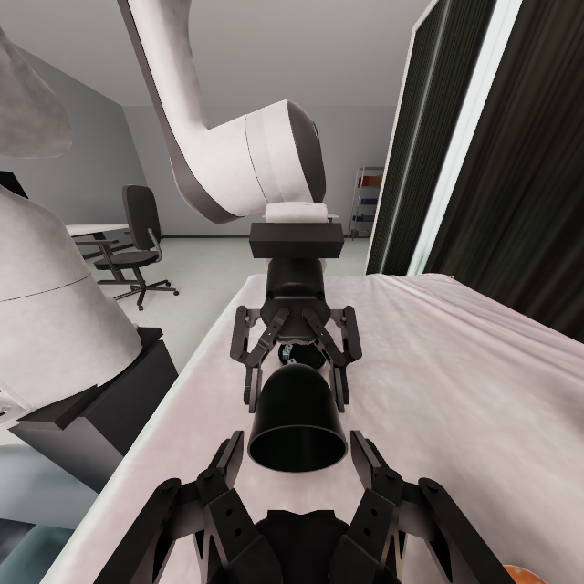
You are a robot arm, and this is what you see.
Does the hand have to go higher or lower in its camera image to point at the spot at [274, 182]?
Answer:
up
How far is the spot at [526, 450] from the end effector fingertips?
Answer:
0.259 m
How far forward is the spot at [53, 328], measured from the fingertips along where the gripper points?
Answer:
0.050 m
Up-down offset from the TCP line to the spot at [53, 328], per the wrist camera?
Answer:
up: 0.085 m
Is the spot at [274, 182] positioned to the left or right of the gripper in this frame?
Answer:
left
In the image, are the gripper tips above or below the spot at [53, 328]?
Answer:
below
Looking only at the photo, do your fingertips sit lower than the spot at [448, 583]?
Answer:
no
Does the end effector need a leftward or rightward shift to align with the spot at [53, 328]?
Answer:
left
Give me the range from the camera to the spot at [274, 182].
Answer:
0.188 m
